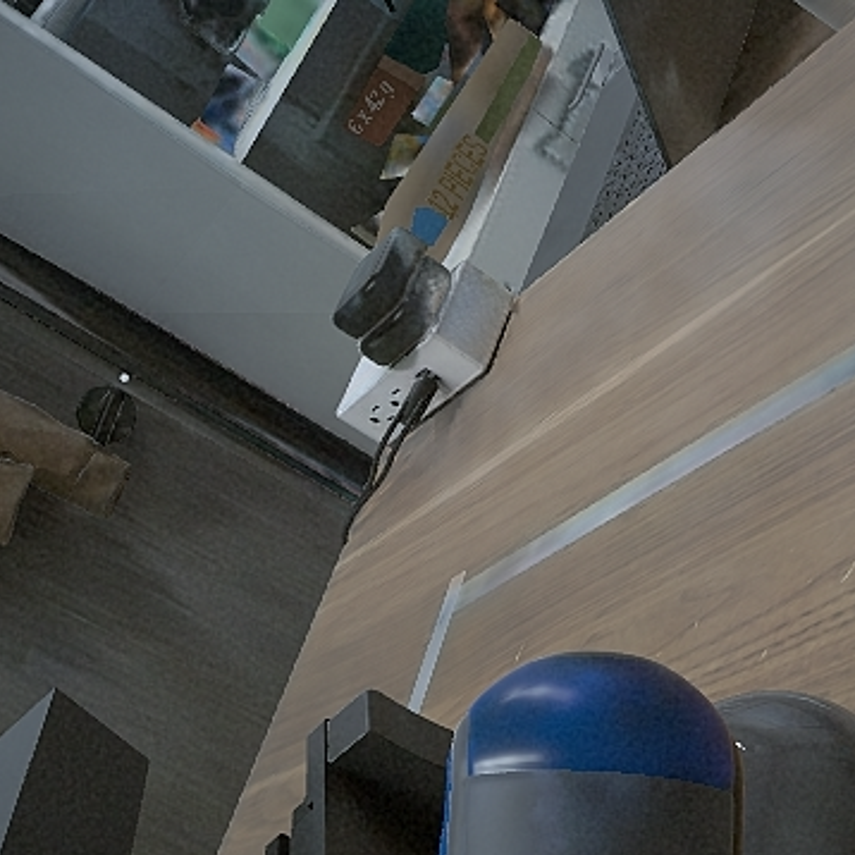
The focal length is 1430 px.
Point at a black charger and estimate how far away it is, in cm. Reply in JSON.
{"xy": [397, 256], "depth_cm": 91.2}
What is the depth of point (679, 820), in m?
0.145
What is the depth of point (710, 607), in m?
0.545
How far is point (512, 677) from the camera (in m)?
0.157
